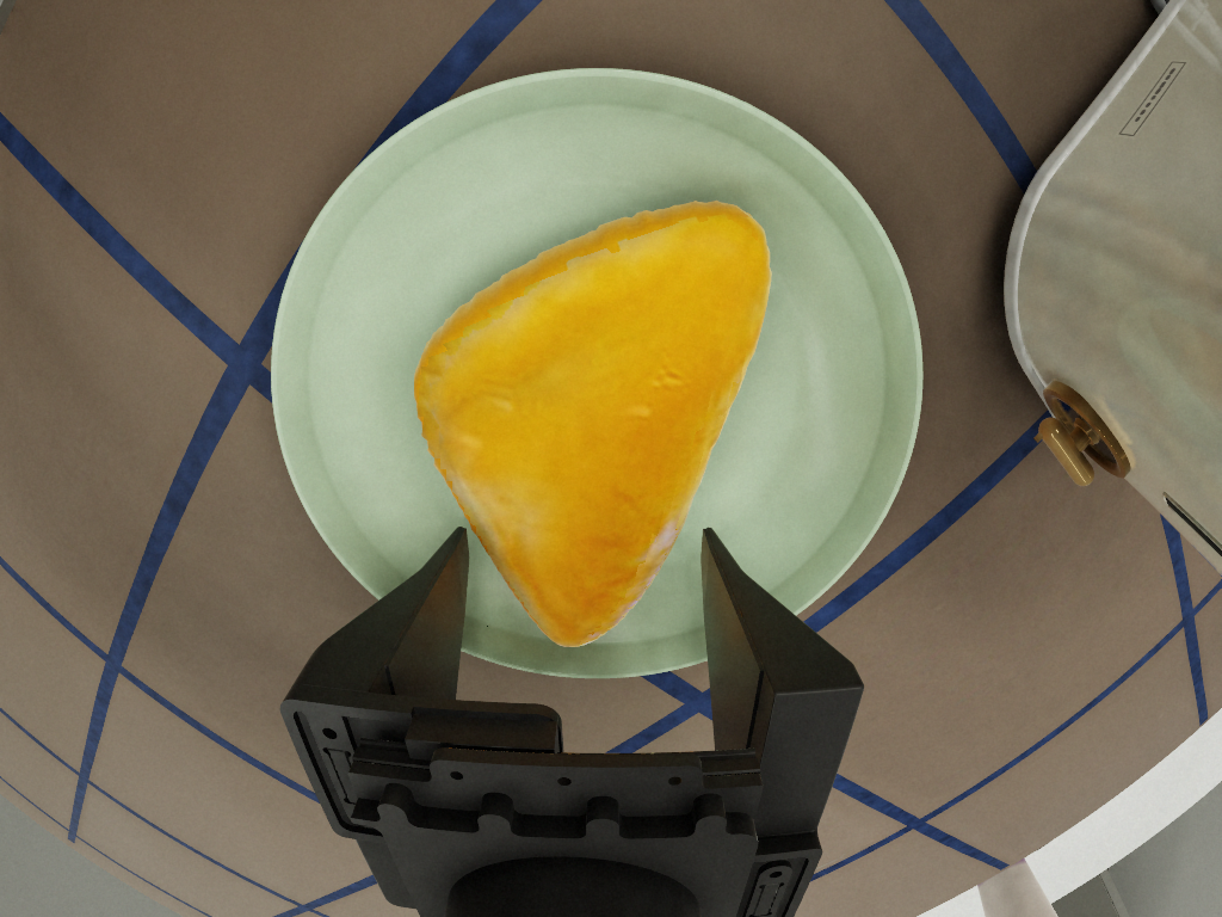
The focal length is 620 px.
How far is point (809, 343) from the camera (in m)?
0.18
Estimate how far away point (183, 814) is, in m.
0.35
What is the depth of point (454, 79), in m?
0.15
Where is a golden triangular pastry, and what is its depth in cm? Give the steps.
Location: (585, 493)
Opposite edges: (432, 336), (711, 451)
Span in pixels = √((711 - 432)² + (451 - 336)²) = 302 px
True span ≈ 8.0 cm
Distance = focal length × true span / span in pixels = 620 × 8.0 / 302 = 16.4 cm
